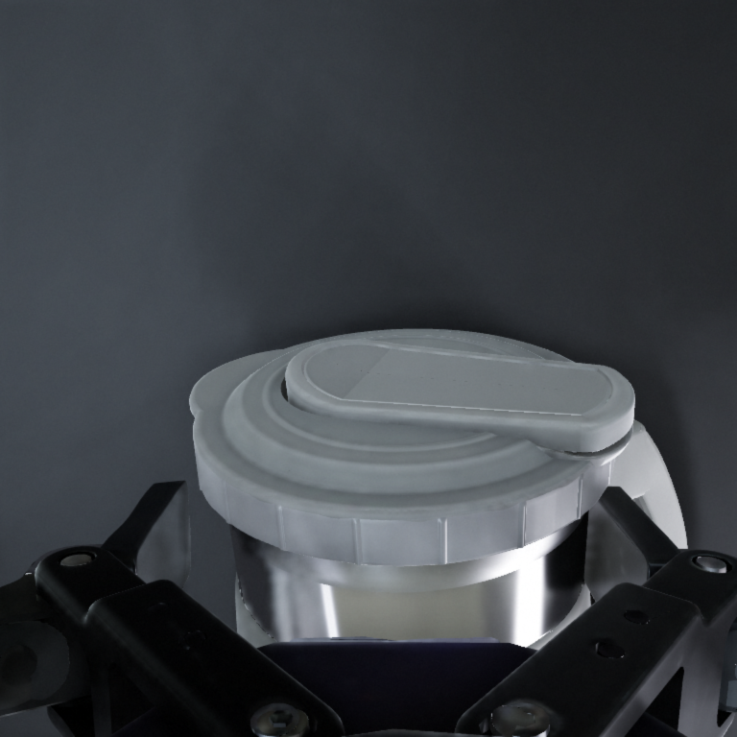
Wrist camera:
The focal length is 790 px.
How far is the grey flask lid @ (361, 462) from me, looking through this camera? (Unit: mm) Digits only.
136
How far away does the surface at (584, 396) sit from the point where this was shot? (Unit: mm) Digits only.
148
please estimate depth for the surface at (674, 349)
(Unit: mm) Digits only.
208
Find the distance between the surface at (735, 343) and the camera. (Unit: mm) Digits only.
207
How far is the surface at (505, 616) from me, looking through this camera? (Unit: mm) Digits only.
144
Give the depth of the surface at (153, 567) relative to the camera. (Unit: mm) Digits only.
142
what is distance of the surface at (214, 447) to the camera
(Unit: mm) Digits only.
150
